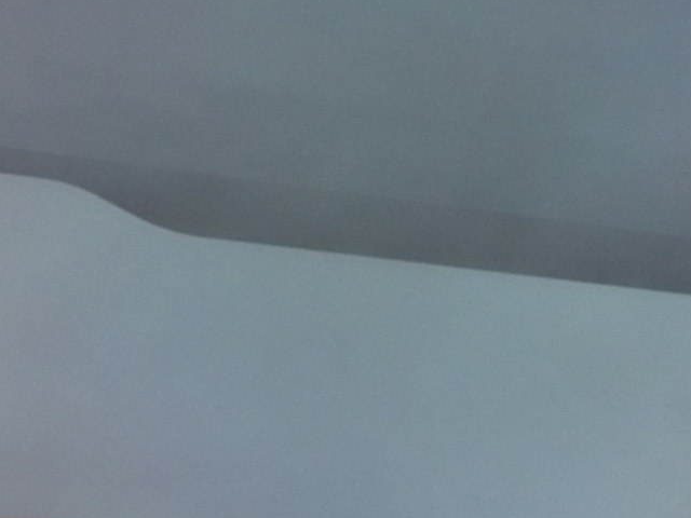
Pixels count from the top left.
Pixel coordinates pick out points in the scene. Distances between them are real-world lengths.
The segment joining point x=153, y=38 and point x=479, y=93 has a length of 13.3 centimetres.
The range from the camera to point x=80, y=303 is 46.2 centimetres.
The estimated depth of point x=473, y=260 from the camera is 57.4 centimetres.
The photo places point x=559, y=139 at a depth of 53.3 centimetres.
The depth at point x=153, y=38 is 47.1 centimetres.
